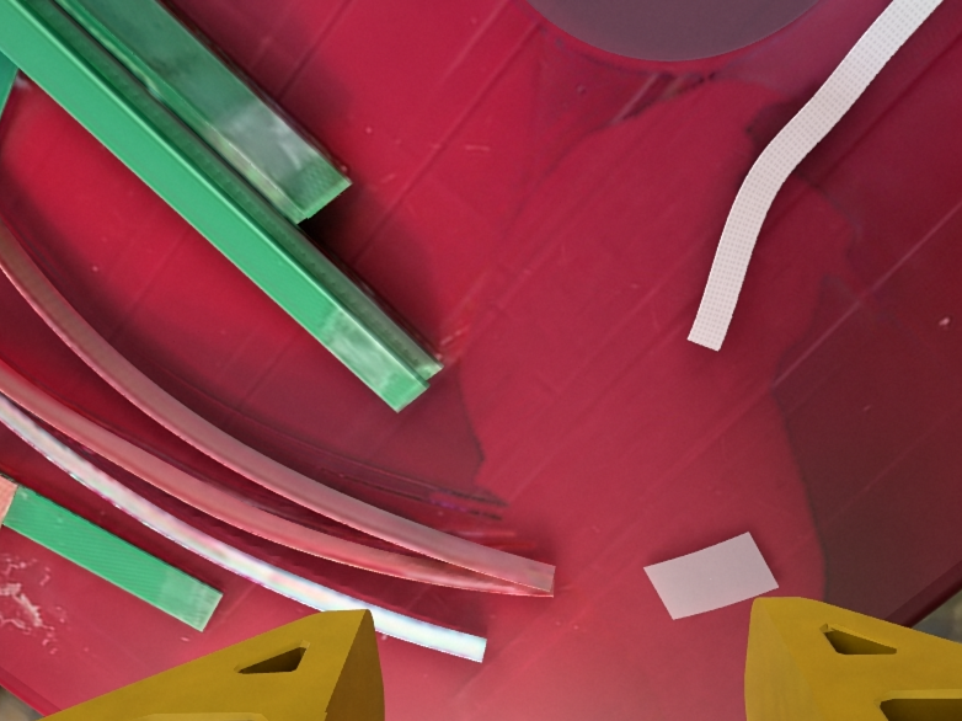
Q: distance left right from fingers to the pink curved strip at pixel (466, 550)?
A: left 0.8 inches
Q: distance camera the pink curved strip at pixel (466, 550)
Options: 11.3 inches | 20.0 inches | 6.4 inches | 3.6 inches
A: 11.3 inches
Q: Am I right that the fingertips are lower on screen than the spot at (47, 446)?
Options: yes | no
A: yes
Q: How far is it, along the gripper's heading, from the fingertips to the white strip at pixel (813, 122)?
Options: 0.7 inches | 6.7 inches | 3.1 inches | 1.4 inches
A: 6.7 inches
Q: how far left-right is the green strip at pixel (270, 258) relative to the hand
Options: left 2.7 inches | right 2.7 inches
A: left 2.7 inches
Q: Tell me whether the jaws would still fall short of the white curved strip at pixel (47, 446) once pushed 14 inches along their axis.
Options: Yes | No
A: No
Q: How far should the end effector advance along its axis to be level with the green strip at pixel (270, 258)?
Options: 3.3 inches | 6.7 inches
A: 6.7 inches
